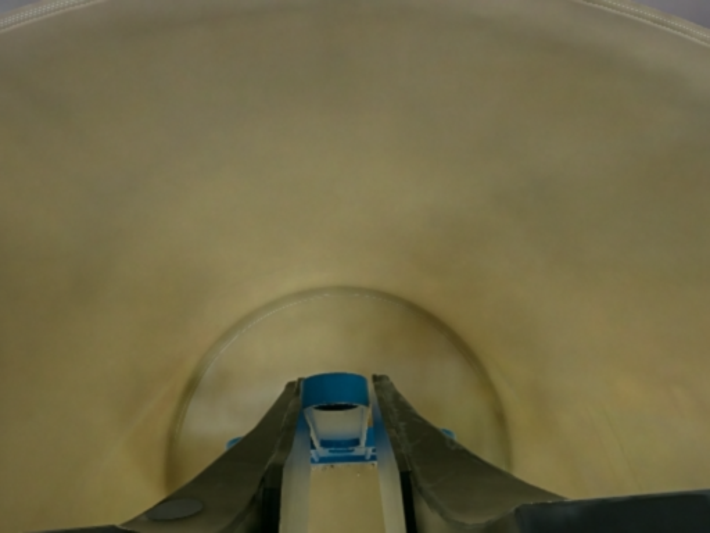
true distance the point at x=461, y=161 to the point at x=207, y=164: 6.0 cm
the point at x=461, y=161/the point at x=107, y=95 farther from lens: the point at x=461, y=161
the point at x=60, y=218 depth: 10.0 cm
